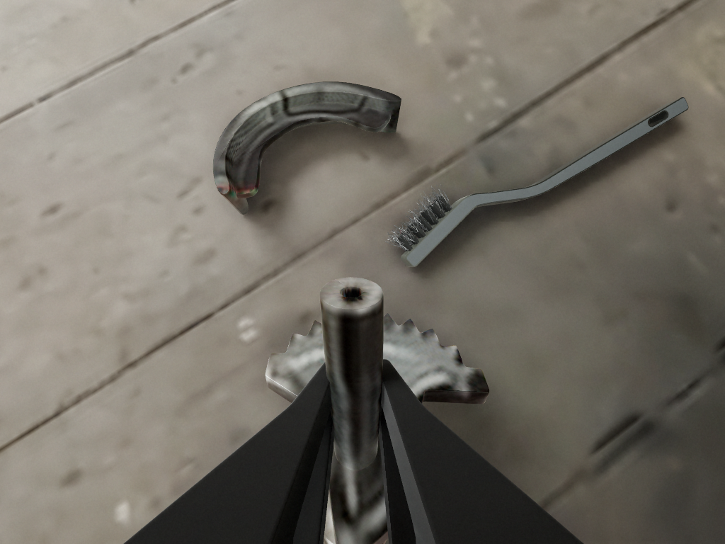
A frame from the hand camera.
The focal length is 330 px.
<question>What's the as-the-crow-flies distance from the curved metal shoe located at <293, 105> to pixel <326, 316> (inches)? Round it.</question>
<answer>6 in</answer>
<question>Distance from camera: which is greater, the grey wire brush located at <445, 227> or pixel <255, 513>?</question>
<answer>the grey wire brush located at <445, 227></answer>
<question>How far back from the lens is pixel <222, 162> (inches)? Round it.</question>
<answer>7 in</answer>
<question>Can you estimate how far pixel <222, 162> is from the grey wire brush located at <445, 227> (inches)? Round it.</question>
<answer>5 in</answer>
